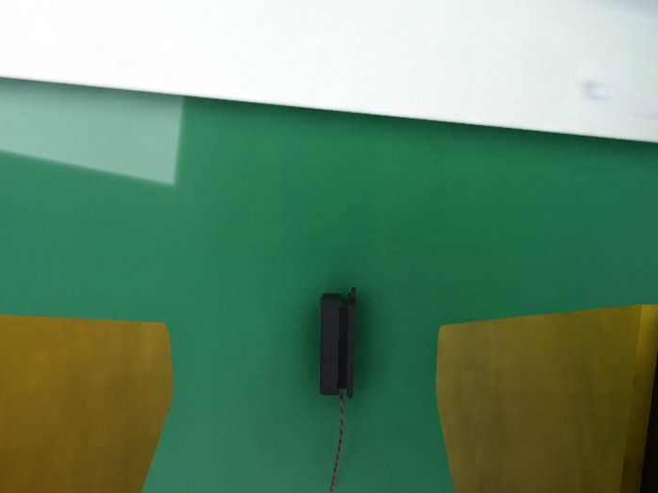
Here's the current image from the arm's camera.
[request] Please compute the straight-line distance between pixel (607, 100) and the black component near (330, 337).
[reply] It comes to 3.4 inches.
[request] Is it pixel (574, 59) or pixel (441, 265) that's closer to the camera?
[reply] The nearer one is pixel (574, 59).
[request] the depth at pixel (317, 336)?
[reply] Somewhere near 5.4 inches.
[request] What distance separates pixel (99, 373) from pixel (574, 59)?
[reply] Straight line: 4.4 inches.
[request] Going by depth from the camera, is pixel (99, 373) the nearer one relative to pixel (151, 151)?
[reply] Yes.
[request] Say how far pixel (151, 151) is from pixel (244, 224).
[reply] My estimate is 1.2 inches.
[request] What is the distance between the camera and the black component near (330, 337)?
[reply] Roughly 5.0 inches.
